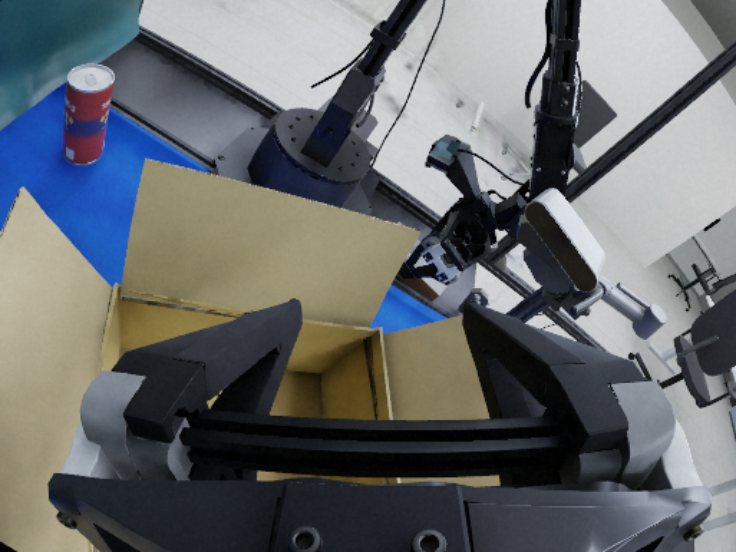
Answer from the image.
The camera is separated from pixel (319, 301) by 12.3 in.
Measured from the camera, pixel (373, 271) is 12.5 in away.
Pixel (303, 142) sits 17.3 in from the camera.
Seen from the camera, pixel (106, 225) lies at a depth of 14.6 in.
